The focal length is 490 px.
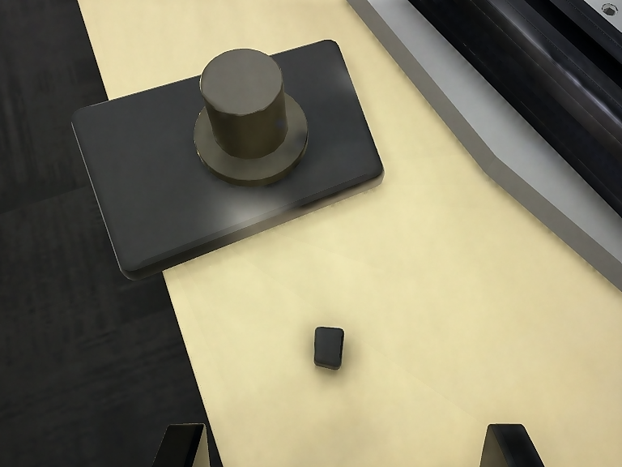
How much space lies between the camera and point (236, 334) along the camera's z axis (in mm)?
151

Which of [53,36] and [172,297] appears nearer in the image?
[172,297]

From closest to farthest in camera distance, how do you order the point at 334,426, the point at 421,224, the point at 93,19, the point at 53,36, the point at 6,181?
the point at 334,426 < the point at 421,224 < the point at 93,19 < the point at 6,181 < the point at 53,36

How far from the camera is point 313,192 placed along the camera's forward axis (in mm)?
161

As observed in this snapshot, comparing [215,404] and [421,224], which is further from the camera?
[421,224]

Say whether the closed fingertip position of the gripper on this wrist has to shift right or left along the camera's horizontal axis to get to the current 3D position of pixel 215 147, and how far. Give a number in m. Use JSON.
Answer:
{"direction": "left", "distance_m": 0.038}

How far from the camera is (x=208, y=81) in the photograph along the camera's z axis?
0.140 meters

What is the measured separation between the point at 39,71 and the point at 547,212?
3.885 ft

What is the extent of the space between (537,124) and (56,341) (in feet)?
2.931

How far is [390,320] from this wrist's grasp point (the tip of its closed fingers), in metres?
0.048

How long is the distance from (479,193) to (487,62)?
44 mm

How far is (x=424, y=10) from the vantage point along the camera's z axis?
182 mm

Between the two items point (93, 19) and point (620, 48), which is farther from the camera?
point (93, 19)

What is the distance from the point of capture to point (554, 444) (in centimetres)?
14.0

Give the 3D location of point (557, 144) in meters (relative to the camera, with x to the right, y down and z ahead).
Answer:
(0.080, -0.029, 0.160)

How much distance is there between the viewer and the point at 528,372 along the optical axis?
5.79 inches

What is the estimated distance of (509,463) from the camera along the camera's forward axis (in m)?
0.093

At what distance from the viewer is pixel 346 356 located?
0.488 feet

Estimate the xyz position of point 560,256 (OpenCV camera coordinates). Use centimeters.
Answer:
(8.2, 0.8, 16.1)

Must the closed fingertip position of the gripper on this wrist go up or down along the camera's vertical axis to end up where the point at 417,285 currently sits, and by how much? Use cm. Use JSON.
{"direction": "up", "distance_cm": 3.0}

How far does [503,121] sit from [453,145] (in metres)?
0.018

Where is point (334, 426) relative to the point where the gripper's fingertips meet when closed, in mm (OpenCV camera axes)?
(-1, 9, 29)

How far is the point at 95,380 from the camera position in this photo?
832 millimetres

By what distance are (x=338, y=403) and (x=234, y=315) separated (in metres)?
0.041

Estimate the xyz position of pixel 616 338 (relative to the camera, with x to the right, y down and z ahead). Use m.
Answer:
(0.094, 0.032, 0.151)

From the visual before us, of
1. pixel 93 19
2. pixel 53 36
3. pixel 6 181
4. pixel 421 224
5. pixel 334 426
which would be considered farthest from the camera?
pixel 53 36

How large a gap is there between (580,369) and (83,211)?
3.155 ft
